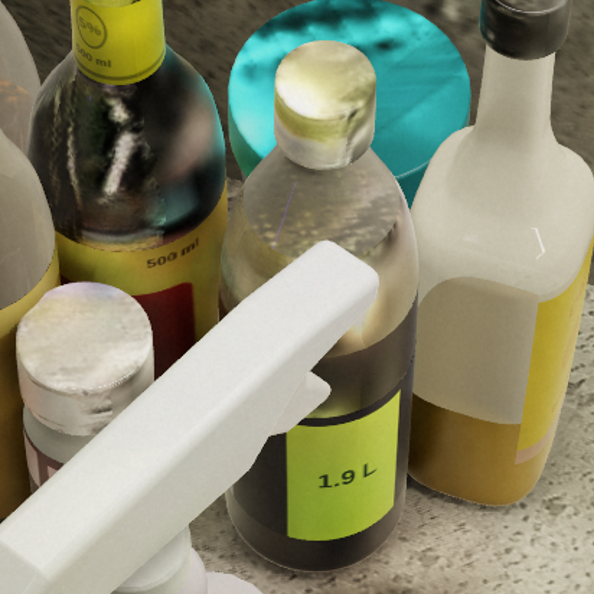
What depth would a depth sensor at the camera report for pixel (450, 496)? 1022 mm
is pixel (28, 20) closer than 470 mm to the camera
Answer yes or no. No
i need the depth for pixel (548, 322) 914 mm
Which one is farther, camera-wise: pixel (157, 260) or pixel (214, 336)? Pixel (157, 260)
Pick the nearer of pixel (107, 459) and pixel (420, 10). Pixel (107, 459)
